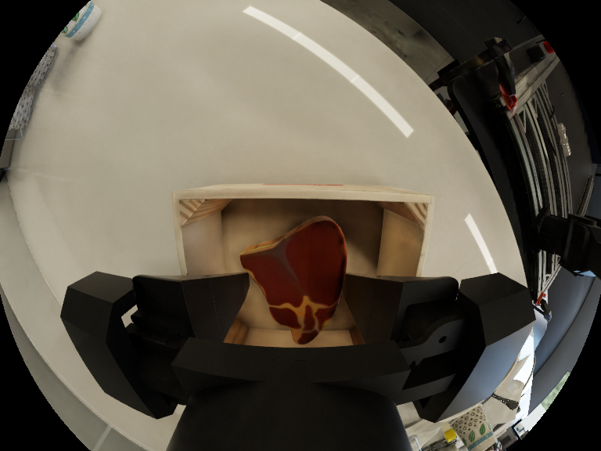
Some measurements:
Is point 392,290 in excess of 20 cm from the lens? No.
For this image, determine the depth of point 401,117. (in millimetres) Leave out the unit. 141
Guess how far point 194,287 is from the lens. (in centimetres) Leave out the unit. 7.3
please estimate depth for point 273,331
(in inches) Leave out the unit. 6.9
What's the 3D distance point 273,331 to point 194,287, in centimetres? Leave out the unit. 12.5
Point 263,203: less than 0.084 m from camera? No.
